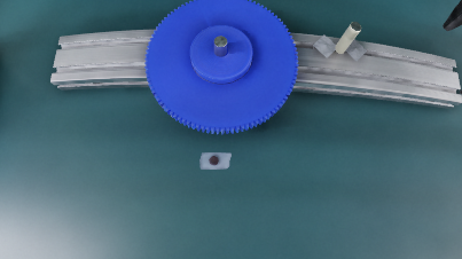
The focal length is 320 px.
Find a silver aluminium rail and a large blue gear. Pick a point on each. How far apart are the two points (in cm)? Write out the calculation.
Silver aluminium rail: at (389, 69), depth: about 31.5 cm
Large blue gear: at (179, 68), depth: about 29.6 cm
Offset in the image plane: about 23.4 cm
Depth offset = 31.5 - 29.6 = 1.9 cm
Total distance = sqrt(offset in the image plane^2 + depth offset^2) = sqrt(23.4^2 + 1.9^2) = 23.5 cm
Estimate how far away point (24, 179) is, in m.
0.339
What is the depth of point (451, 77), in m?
0.313
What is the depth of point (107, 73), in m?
0.319
